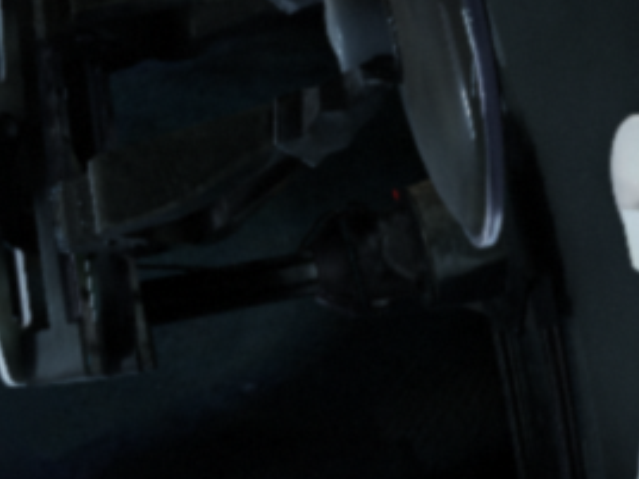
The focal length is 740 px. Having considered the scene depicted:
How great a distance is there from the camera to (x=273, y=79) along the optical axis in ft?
2.855

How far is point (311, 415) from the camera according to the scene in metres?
0.880

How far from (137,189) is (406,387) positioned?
763 mm

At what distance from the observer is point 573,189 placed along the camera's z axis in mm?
591

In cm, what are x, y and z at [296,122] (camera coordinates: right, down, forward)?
(-0.5, -2.8, 17.8)

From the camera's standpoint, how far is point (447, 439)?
35.42 inches

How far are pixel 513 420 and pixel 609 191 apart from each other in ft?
1.387

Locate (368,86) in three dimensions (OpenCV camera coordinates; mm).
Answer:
(12, -37, 177)

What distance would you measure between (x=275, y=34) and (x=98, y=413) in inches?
20.12

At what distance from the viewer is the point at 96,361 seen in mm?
191

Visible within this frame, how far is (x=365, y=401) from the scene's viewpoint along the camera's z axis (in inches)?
34.91

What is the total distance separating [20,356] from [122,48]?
98 mm

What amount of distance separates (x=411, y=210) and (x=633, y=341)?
0.245 metres

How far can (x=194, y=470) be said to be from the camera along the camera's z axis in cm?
86.0

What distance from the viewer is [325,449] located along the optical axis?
87.0 cm

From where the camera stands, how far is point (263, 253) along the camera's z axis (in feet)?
3.051

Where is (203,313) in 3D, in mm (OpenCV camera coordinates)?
(-101, 65, 645)
